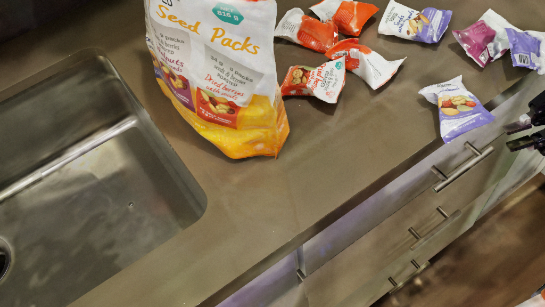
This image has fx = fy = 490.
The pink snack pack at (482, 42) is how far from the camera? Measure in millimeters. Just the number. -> 724
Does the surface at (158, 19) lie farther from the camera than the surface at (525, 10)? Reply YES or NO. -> NO
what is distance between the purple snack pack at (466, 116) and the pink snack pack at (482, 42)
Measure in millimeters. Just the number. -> 148
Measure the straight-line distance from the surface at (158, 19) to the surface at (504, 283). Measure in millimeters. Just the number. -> 1328
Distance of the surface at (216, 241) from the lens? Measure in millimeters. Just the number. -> 617
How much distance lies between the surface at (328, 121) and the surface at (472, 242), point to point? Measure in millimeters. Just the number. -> 1039
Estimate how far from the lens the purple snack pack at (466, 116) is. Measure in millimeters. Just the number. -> 649
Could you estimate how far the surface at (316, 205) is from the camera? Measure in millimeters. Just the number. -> 631
